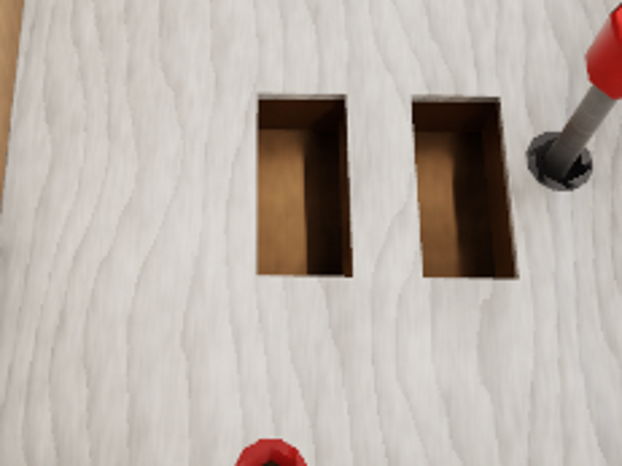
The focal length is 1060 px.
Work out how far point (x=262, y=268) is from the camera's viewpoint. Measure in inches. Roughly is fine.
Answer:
7 inches.
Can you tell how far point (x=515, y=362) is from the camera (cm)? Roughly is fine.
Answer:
15 centimetres.
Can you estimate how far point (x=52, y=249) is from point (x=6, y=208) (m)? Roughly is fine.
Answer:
0.01 metres.
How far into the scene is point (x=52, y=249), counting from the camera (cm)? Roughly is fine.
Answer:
15 centimetres.
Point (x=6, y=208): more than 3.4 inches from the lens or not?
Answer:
Yes.
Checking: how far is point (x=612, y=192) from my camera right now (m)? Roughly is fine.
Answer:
0.16 metres.
